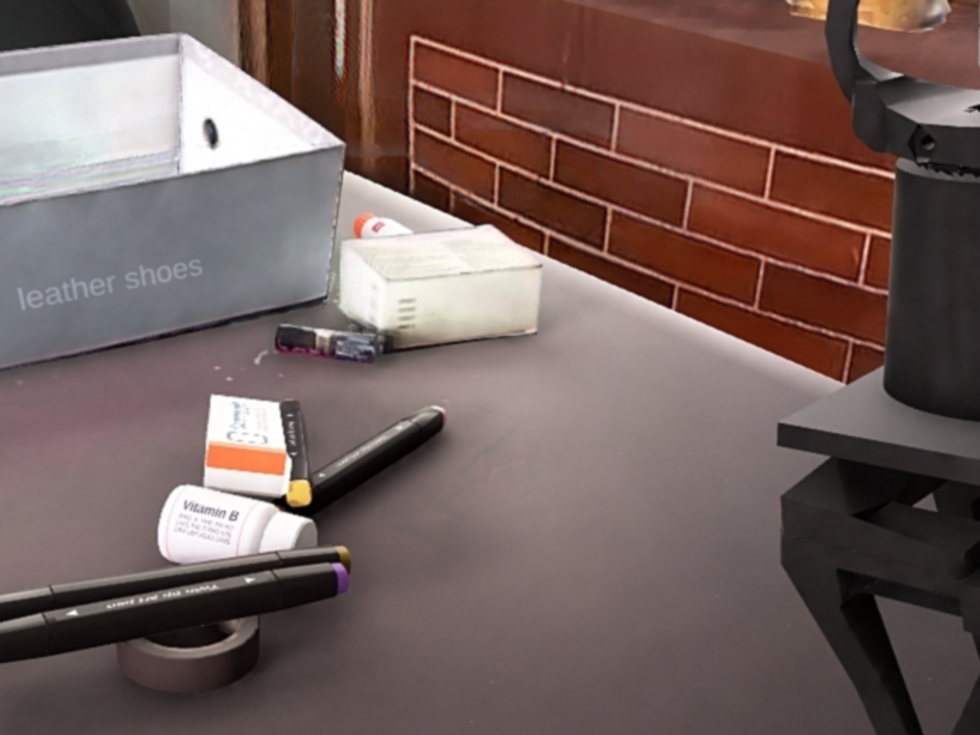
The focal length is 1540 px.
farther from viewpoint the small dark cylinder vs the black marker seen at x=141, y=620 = The small dark cylinder
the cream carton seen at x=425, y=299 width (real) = 4.9 inches
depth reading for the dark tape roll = 23.2 inches
